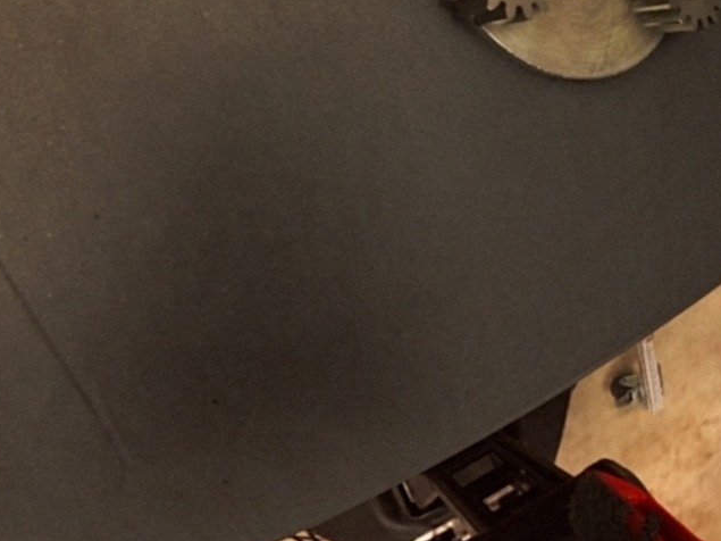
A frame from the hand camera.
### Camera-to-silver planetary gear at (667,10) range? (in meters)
Around 0.248 m.

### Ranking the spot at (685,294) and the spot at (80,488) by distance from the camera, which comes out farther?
The spot at (685,294).

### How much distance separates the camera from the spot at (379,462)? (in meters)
Around 0.285 m.

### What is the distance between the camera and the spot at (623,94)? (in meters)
Around 0.278 m.

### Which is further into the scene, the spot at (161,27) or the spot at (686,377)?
The spot at (686,377).

